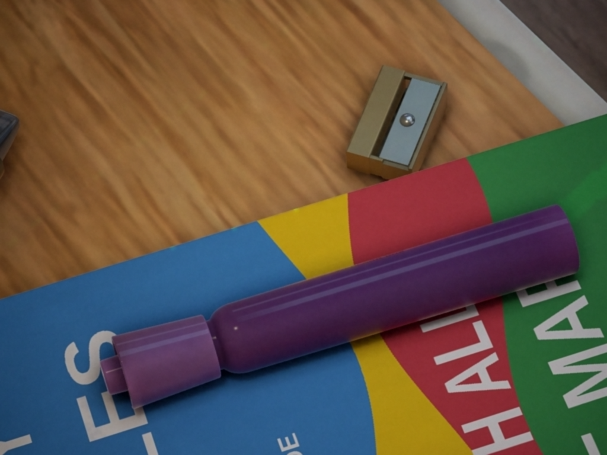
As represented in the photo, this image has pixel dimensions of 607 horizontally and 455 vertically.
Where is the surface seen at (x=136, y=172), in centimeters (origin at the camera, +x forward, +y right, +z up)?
(63.7, -4.7, 1.6)

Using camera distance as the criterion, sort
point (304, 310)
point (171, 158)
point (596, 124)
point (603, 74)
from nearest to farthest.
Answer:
point (304, 310)
point (596, 124)
point (171, 158)
point (603, 74)

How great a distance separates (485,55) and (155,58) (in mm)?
97

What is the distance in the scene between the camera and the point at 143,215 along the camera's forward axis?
24.73 inches

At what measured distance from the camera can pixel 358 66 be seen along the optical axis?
2.148 ft

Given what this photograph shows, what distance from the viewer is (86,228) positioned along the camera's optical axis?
627 mm

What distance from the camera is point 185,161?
2.094 ft

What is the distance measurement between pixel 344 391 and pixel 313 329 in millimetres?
17

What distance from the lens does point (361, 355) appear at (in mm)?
556

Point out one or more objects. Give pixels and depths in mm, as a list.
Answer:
- purple marker [334,321]: 548 mm
- pencil sharpener [401,117]: 630 mm

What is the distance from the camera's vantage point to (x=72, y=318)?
1.858ft

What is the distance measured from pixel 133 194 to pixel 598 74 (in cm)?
98.9

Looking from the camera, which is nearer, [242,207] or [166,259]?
[166,259]

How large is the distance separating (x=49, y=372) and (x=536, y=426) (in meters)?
0.121

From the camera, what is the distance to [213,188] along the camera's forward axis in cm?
63.2

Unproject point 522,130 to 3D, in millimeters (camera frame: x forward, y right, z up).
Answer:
(638, 62, 28)

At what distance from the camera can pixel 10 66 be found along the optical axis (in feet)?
2.172

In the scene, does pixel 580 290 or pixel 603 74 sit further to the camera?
pixel 603 74
